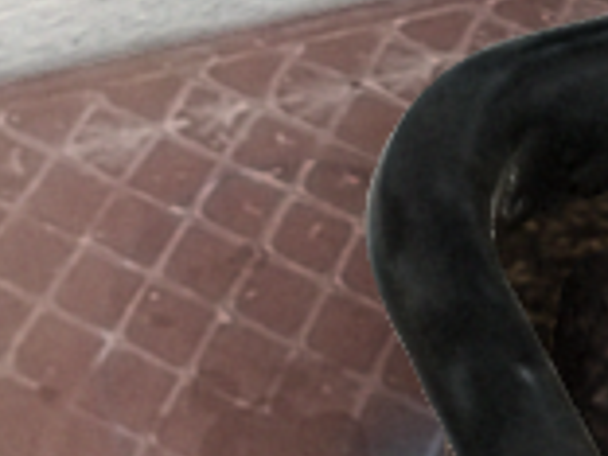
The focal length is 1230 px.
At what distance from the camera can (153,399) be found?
0.336 metres

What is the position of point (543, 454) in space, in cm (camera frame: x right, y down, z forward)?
(3.5, 3.4, 18.8)

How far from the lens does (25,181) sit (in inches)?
14.40

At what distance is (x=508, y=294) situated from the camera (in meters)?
0.205

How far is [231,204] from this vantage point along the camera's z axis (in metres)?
0.371

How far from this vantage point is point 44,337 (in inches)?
13.41

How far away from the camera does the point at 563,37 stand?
0.233m

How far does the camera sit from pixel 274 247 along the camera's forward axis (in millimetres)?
365

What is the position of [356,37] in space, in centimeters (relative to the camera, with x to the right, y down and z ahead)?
(1.6, -6.1, 40.9)

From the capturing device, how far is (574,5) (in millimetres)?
427

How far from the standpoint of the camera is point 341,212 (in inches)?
14.75

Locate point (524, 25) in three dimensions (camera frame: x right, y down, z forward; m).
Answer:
(0.070, -0.065, 0.420)
